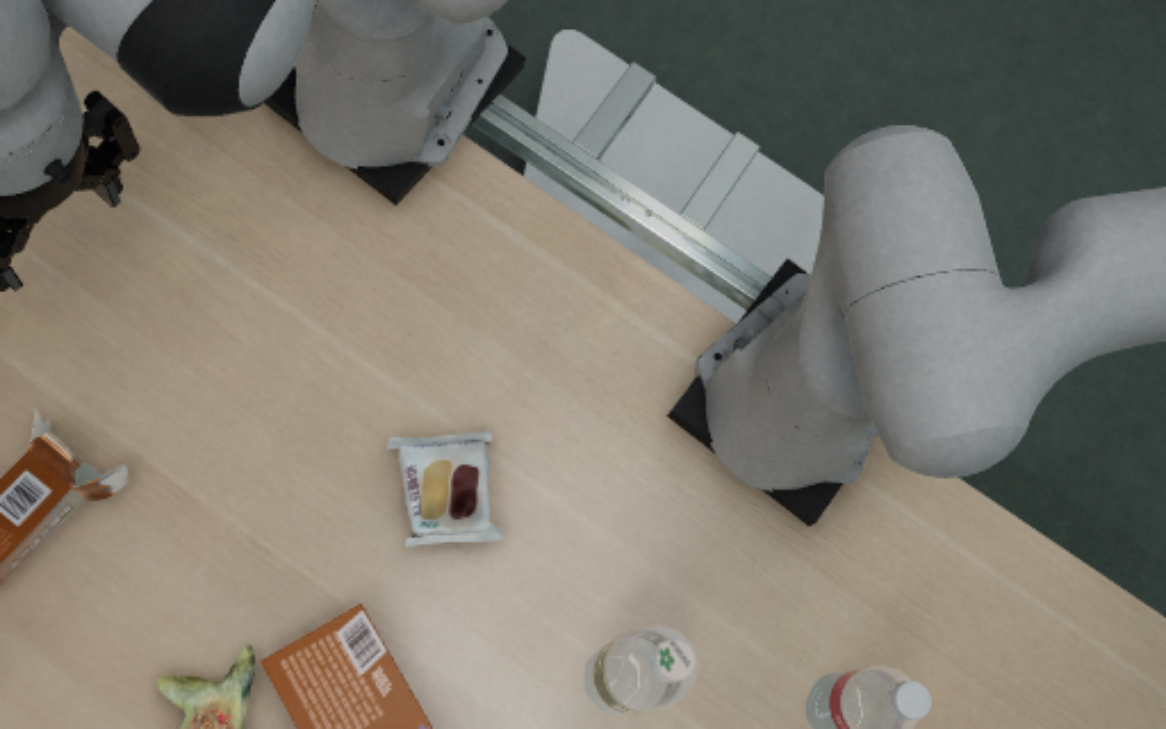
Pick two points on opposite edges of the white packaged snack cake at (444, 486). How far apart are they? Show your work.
Physical size: about 9.4 cm
Opposite edges: (439, 437), (451, 542)
Apparent size = sqrt((451 - 439)^2 + (542 - 437)^2) = 106 px
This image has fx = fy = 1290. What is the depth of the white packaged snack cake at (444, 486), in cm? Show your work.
Distance from the camera = focal length * physical size / apparent size = 1290 * 9.4 / 106 = 114.4 cm
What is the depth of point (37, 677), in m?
1.069
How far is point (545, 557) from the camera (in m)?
1.171
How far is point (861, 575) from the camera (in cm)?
121.7
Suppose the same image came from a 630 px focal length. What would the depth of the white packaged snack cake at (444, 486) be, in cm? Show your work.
Distance from the camera = focal length * physical size / apparent size = 630 * 9.4 / 106 = 55.9 cm
